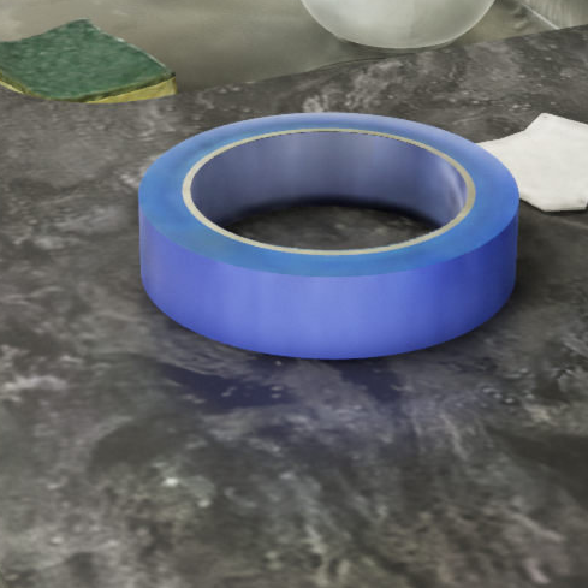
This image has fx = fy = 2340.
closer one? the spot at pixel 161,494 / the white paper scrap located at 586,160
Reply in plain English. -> Closer: the spot at pixel 161,494
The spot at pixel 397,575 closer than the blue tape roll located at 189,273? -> Yes.
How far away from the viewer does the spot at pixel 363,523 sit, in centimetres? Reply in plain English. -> I'd estimate 54.8 cm.
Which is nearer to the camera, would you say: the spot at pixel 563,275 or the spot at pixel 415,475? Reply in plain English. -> The spot at pixel 415,475 sits closer.
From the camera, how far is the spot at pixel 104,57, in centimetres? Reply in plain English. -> Maybe 114.3 cm.
